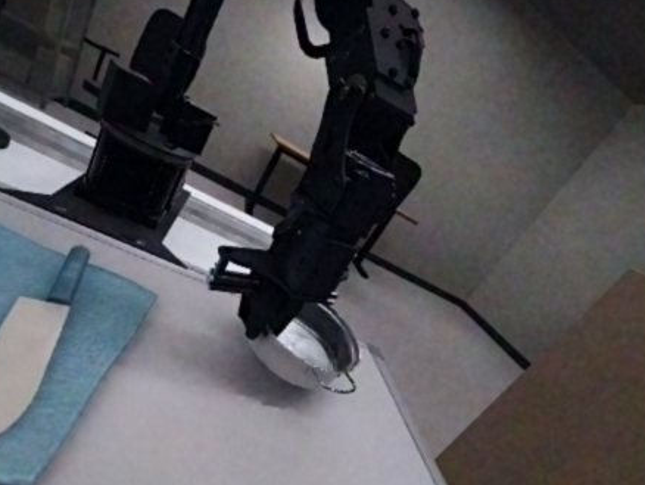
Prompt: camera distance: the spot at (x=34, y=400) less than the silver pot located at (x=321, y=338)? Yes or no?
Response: Yes

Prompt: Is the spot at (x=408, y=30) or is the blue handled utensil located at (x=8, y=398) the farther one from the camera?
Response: The spot at (x=408, y=30)

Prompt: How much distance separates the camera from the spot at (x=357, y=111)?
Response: 187 mm

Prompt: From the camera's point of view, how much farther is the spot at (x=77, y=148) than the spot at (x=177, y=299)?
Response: 193 mm

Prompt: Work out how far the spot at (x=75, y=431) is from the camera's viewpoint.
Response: 153 mm

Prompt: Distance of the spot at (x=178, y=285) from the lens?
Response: 314 mm

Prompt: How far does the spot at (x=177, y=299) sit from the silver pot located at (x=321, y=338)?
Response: 134 mm

